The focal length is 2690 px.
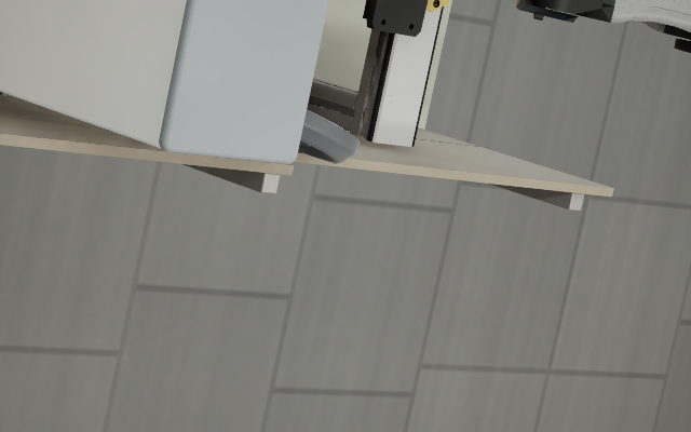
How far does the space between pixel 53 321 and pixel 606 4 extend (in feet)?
5.341

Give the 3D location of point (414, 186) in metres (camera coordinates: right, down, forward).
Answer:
(0.108, -0.047, 4.221)

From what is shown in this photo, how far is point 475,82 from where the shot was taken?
13.965ft

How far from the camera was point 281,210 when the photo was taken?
4049 mm

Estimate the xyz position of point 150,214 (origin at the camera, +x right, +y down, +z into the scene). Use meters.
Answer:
(-0.282, -0.002, 3.885)

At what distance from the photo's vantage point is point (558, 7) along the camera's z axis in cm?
232.5

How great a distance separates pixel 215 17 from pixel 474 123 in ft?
7.094

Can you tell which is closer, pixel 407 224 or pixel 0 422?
pixel 0 422

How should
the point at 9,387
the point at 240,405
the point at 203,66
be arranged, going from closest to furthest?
the point at 203,66
the point at 9,387
the point at 240,405

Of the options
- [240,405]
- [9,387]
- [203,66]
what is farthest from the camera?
[240,405]

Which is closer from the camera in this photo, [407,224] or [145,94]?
[145,94]

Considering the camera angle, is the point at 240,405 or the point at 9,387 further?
the point at 240,405

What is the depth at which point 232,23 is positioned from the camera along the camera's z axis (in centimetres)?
214.9

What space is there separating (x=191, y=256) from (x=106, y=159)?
0.231 m

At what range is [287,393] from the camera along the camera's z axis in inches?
163.25

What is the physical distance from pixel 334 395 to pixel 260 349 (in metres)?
0.185

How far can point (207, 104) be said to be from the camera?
2.152 metres

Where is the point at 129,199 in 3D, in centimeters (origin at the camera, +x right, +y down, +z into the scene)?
(-31.0, -2.4, 385.3)

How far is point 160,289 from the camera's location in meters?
3.930

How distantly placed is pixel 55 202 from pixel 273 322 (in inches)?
18.72

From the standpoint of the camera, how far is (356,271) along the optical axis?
13.722 ft

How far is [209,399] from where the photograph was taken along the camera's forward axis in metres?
4.044

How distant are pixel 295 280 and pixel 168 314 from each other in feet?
0.790
